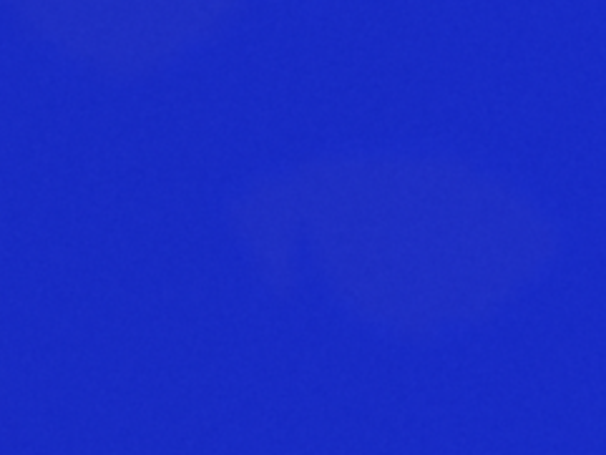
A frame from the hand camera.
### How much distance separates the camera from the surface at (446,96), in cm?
The surface at (446,96) sits about 2.0 cm away.

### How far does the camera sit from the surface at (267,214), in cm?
I'd say 2.1 cm.

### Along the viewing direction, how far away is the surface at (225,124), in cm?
About 2.0 cm.

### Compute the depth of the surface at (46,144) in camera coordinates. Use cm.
Looks like 2.1 cm.

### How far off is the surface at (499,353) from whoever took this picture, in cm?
Looks like 2.3 cm.

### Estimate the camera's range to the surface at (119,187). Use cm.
Its depth is about 2.1 cm.

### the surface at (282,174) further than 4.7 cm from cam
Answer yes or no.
no

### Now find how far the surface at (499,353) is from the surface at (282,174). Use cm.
I get 0.4 cm.

